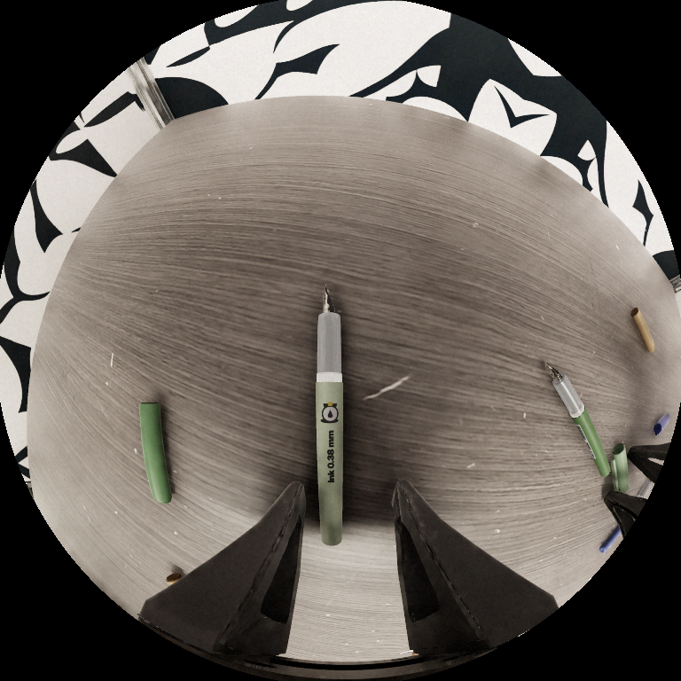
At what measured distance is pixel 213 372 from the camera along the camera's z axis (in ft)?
0.367

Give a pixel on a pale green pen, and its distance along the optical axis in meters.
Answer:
(333, 393), 0.097 meters

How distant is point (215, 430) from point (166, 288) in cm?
9.8

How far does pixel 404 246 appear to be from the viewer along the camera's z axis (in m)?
0.126

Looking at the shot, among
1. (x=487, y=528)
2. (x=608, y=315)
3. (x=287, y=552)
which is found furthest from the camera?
(x=608, y=315)

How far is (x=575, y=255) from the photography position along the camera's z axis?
0.126 m

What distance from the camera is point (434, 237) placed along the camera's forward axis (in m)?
0.128

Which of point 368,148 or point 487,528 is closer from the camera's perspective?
point 487,528

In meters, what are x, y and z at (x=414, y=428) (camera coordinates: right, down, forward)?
(0.035, 0.041, 0.103)

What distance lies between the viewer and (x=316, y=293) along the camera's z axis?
12.0 centimetres

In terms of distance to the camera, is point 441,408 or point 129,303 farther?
point 129,303

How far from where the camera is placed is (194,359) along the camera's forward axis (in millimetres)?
114

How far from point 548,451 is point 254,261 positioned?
211 mm

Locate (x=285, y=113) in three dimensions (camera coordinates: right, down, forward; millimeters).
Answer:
(-62, -258, 179)

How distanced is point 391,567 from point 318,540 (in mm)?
44

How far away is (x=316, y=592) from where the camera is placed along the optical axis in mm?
79

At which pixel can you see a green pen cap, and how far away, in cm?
(154, 465), 8.8 cm

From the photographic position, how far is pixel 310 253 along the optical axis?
0.126 metres

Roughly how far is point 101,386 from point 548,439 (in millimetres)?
305
